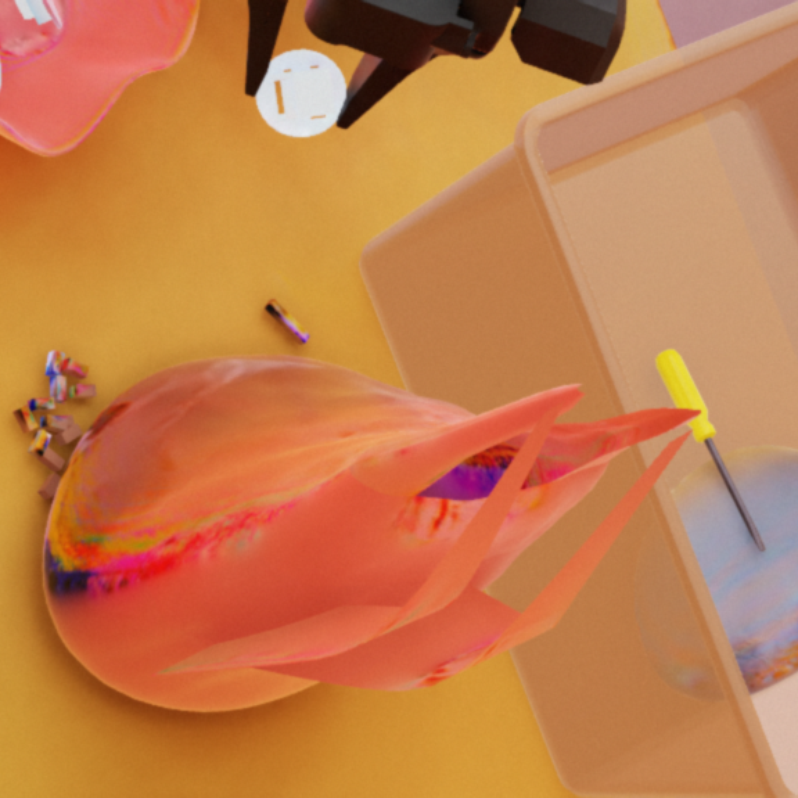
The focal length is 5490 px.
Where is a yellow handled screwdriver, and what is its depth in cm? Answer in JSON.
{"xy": [665, 359], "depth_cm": 233.2}
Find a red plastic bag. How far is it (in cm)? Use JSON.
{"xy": [254, 593], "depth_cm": 199.0}
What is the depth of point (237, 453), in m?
2.04
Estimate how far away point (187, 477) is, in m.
2.05
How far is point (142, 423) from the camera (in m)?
2.11
